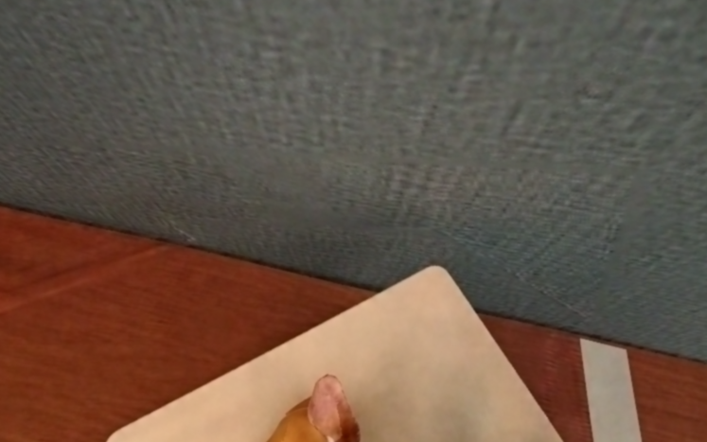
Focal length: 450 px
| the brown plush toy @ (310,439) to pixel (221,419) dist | 0.044 metres |
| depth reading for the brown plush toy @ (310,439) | 0.140 metres |
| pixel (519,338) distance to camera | 0.294 metres |
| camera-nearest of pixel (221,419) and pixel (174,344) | pixel (221,419) |
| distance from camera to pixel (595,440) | 0.270 metres |
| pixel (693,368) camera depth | 0.296 metres |
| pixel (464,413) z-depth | 0.174 metres |
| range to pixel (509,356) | 0.288 metres |
